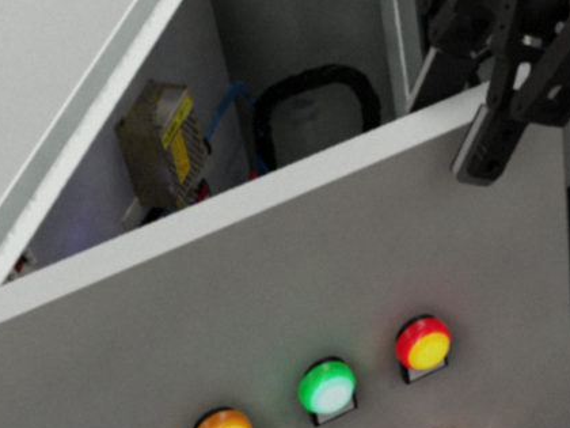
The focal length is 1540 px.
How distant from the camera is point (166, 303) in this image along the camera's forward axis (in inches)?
27.59

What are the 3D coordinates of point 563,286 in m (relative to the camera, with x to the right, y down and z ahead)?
(0.149, 0.038, 0.814)

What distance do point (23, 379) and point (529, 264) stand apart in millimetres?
267

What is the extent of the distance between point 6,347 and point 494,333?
269mm

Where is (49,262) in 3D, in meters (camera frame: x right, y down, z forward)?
(-0.165, 0.035, 1.099)

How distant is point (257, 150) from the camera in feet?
4.62

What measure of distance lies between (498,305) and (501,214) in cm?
6.2

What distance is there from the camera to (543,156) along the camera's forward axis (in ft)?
2.46

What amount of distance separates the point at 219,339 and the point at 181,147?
0.49 m

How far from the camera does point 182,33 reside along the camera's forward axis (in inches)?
49.96

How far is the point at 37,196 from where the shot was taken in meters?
0.75

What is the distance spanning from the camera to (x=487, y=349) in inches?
32.18

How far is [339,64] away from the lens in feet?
4.29

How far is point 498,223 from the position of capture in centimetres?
76.4

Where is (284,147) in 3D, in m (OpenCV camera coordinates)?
(0.000, -0.060, 1.405)

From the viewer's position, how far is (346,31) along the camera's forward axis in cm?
128.9
